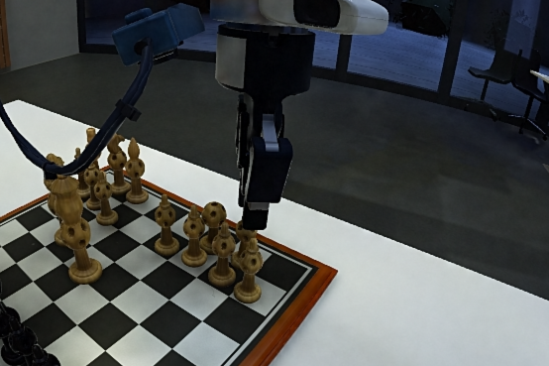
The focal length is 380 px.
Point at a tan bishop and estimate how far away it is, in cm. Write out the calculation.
Pixel: (135, 166)
Edges: (135, 139), (137, 204)
Span in pixels = √((137 − 135)² + (204 − 139)²) = 65 px
Physical span ≈ 8.3 cm
Depth = focal length × physical span / span in pixels = 380 × 8.3 / 65 = 48.5 cm
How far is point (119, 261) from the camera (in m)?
0.379
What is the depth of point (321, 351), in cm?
30.7
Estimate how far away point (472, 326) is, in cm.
32.0
